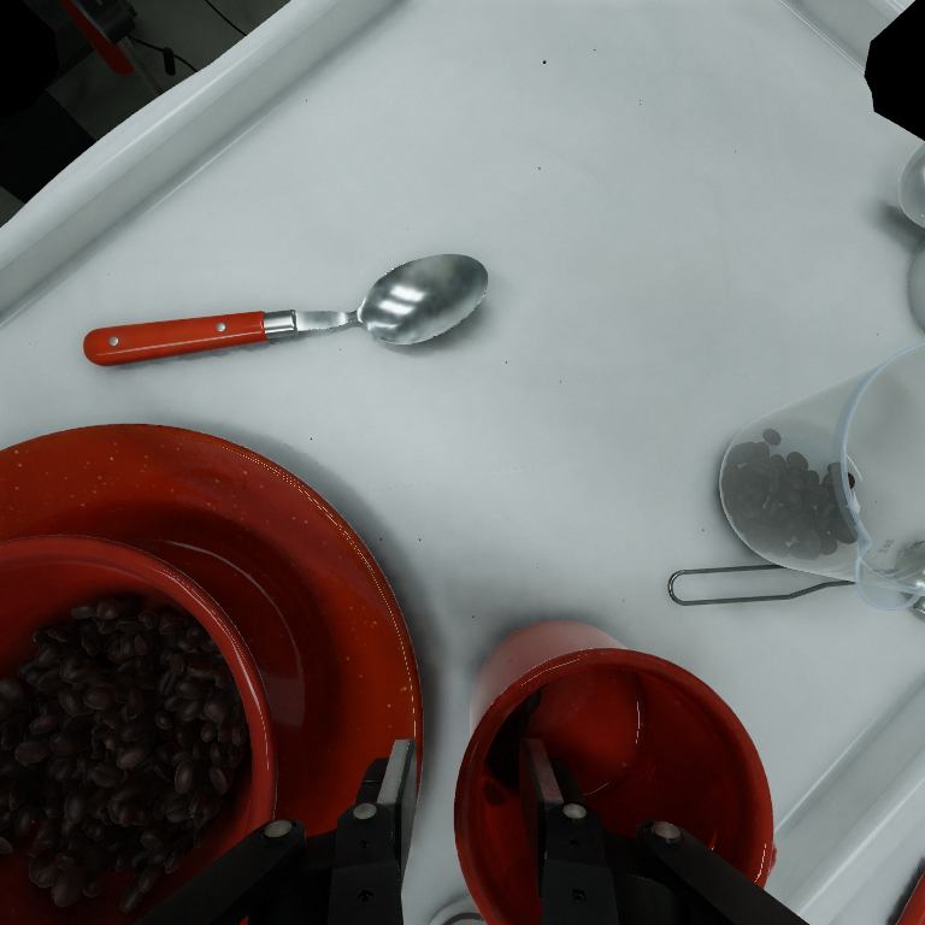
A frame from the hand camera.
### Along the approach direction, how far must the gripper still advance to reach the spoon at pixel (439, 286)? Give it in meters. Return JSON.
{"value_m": 0.059}

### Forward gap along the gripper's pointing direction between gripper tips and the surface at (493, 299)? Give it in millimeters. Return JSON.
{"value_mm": 69}

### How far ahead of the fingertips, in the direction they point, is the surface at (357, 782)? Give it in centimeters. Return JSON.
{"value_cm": 4.8}

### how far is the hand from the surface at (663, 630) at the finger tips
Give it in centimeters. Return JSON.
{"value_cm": 11.5}

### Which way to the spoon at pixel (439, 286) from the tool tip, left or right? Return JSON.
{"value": "left"}

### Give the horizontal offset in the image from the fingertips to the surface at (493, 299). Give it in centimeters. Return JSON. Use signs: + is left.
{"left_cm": -1.4}

